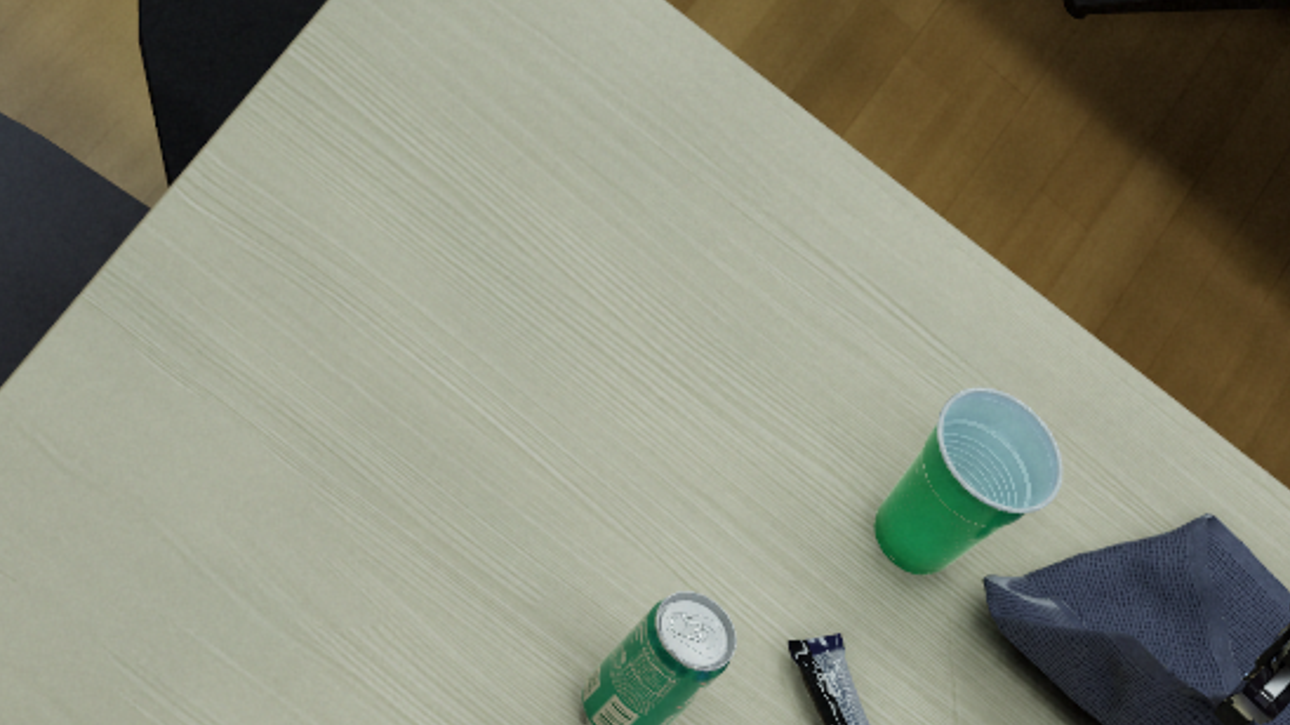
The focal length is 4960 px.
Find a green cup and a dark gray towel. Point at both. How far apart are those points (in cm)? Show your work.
Green cup: pixel (940, 509), depth ≈ 316.3 cm
Dark gray towel: pixel (1199, 627), depth ≈ 333.8 cm
Offset in the image plane ≈ 18.3 cm
Depth offset = 333.8 - 316.3 = 17.5 cm
Total distance = √(offset in the image plane² + depth offset²) = √(18.3² + 17.5²) = 25.3 cm
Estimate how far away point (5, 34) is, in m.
3.94
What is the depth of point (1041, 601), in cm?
325.8
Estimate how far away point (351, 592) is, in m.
2.98
